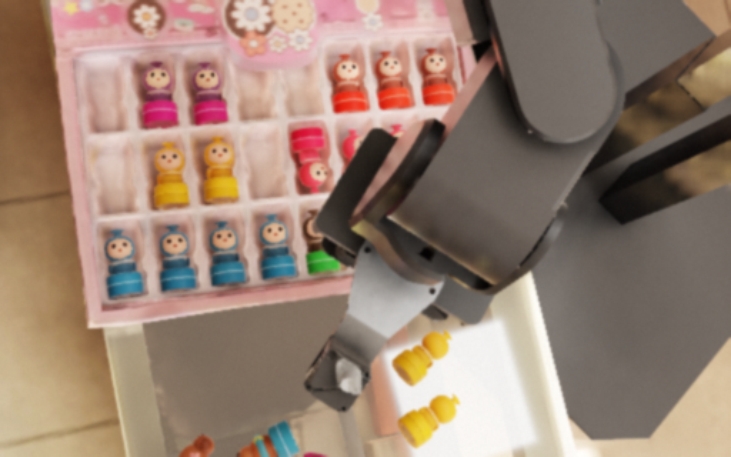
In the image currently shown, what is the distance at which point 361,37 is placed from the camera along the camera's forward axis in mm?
697

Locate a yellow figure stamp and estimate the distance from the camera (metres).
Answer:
(420, 360), 0.670 metres

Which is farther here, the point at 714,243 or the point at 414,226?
the point at 714,243

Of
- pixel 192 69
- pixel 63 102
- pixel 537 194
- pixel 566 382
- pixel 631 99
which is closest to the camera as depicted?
pixel 537 194

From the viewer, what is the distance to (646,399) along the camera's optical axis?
1.464 metres

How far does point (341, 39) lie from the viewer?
693 millimetres

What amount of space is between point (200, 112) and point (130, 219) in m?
0.083

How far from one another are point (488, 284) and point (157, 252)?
0.259 metres

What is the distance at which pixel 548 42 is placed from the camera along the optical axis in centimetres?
41.7

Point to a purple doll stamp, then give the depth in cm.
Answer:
(162, 94), 66.6 cm

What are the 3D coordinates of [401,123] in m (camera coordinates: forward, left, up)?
(0.713, -0.025, 0.073)

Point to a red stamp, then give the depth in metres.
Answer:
[343, 67], 0.692 metres

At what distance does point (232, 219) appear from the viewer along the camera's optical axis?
674mm

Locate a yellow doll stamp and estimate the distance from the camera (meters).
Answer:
[220,153], 0.663 meters

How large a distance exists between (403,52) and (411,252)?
26.4 cm

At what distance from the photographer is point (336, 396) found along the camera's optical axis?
510 millimetres

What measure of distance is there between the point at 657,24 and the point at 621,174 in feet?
0.824

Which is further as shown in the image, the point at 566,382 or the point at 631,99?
the point at 566,382

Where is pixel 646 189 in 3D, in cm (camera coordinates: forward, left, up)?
(138.0, -37.5, 5.3)

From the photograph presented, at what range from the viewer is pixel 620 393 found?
1.457 m

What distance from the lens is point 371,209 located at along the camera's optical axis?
0.474 m
